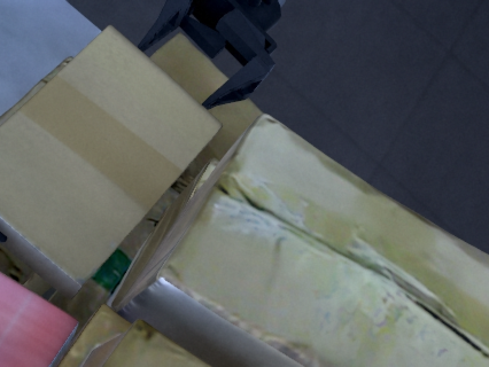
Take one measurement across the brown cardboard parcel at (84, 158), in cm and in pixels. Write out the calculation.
Actual size: about 13.9 cm
Edge pixels: (23, 104), (146, 214)
Size in the image = sqrt((146 - 23)^2 + (214 - 104)^2) = 165 px
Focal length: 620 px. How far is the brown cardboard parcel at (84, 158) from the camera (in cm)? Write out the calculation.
Distance from the camera = focal length * actual size / size in the image = 620 * 13.9 / 165 = 52.2 cm
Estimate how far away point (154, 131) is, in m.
0.543
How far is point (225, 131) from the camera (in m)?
0.728
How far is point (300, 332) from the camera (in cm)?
33.7
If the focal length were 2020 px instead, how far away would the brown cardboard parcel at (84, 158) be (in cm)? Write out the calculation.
Distance from the camera = focal length * actual size / size in the image = 2020 * 13.9 / 165 = 170.2 cm
